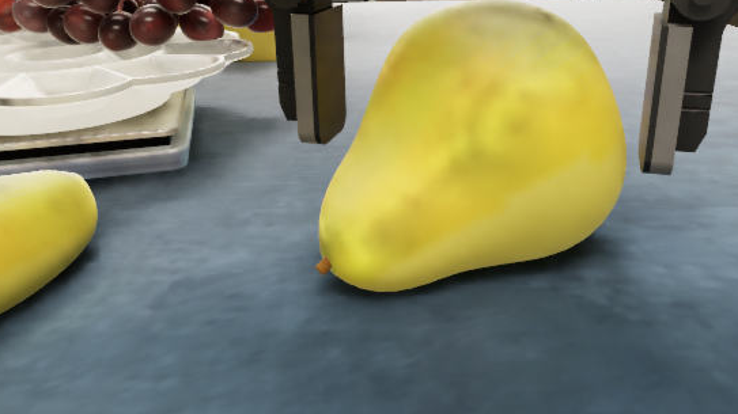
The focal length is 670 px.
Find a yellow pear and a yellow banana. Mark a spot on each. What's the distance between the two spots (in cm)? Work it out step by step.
Yellow pear: at (441, 141), depth ≈ 16.3 cm
Yellow banana: at (29, 221), depth ≈ 17.1 cm
Difference in the image plane ≈ 10.6 cm
Depth difference = 17.1 - 16.3 = 0.8 cm
Straight-line distance = sqrt(difference in the image plane^2 + depth difference^2) = sqrt(10.6^2 + 0.8^2) = 10.6 cm
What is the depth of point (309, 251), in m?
0.20
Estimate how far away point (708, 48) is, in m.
0.15
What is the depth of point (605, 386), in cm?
14.0
